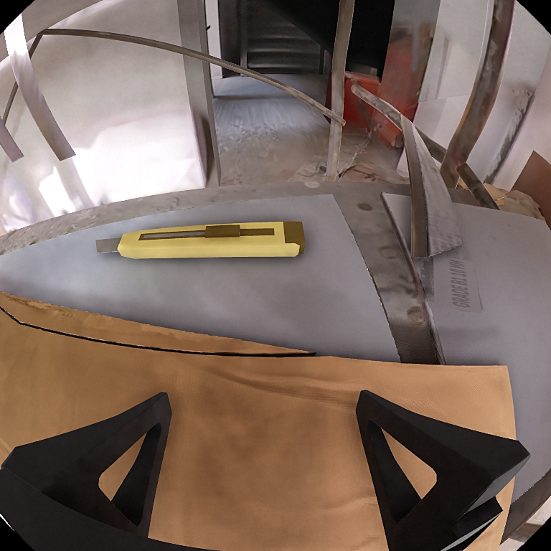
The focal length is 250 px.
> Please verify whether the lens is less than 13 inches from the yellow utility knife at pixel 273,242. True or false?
True
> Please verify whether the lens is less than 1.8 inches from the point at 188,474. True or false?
False
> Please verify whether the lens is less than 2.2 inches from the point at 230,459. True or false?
False
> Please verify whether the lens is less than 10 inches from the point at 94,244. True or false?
True
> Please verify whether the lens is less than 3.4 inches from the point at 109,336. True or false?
False
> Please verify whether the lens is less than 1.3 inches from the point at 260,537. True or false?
False
